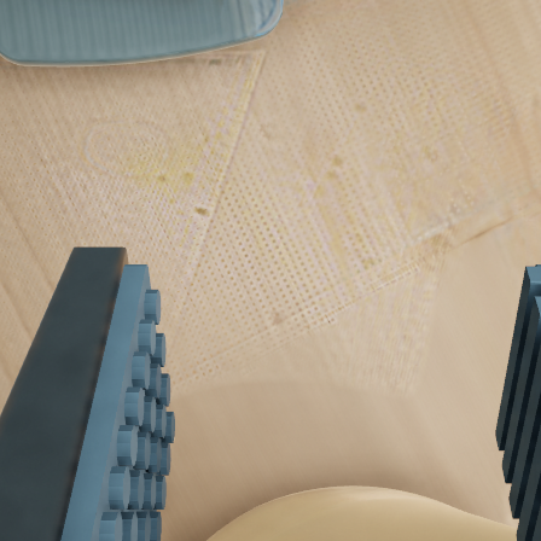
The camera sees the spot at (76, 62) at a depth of 24.6 cm.
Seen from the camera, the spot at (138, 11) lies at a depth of 24.9 cm.
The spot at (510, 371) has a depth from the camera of 9.3 cm.
